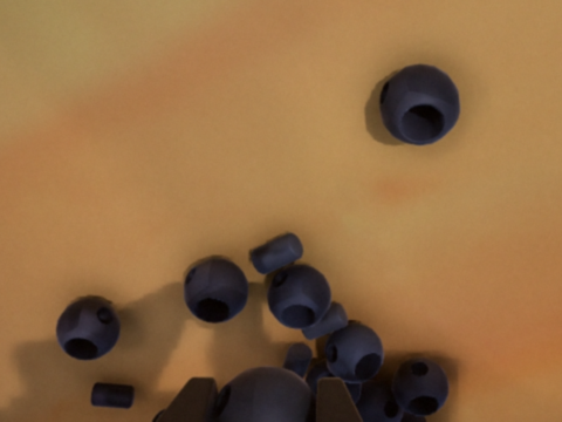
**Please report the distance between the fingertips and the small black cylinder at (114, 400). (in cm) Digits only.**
13.6

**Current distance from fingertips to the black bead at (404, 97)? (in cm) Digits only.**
6.7

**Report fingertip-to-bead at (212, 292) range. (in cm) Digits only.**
7.4

